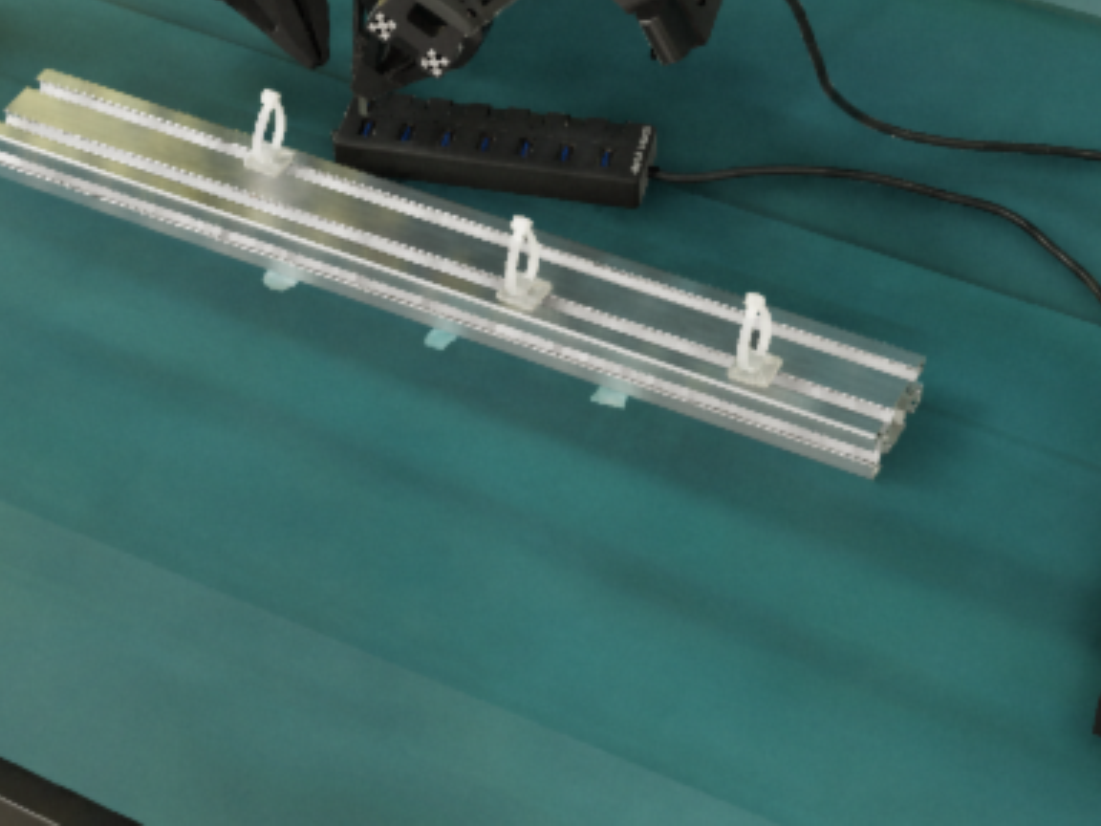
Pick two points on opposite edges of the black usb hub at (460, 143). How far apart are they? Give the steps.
Physical span: about 17.0 cm
Opposite edges: (338, 128), (661, 169)
Span in the image = sqrt((661 - 338)^2 + (169 - 128)^2) = 326 px
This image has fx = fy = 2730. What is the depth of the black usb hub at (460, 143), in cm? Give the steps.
Depth = focal length * physical span / span in the image = 2730 * 17.0 / 326 = 142.4 cm
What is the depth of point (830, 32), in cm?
150.1
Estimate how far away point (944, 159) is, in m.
1.42
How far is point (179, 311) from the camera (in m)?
1.35
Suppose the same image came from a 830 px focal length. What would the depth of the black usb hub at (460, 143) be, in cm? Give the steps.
Depth = focal length * physical span / span in the image = 830 * 17.0 / 326 = 43.3 cm
